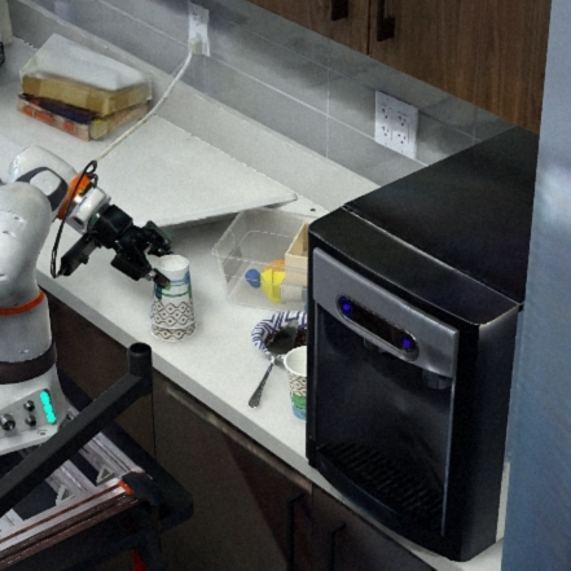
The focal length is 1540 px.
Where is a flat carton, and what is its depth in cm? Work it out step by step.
Position in the image: (101, 84)
Opposite edges: (29, 60), (151, 92)
Apparent size = sqrt((151 - 29)^2 + (92 - 60)^2) = 126 px
True size ≈ 30.9 cm
Depth = focal length * true size / apparent size = 1540 * 30.9 / 126 = 377.7 cm
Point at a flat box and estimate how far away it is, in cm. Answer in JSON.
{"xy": [43, 108], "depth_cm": 355.1}
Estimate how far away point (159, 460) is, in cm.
298.4
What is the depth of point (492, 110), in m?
2.30
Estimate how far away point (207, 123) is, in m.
3.48
